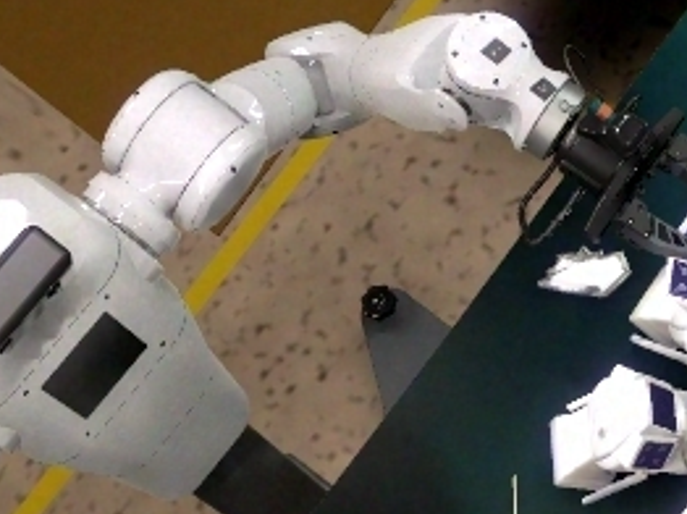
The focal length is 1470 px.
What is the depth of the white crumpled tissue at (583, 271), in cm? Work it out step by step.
True size ≈ 9.1 cm
Edge pixels: (552, 267), (626, 277)
Size in the image = √((626 - 552)² + (277 - 267)²) = 75 px
Distance = focal length · true size / size in the image = 1470 · 9.1 / 75 = 178.4 cm
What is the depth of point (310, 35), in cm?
156.3
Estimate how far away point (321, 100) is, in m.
1.571
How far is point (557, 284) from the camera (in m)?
1.780
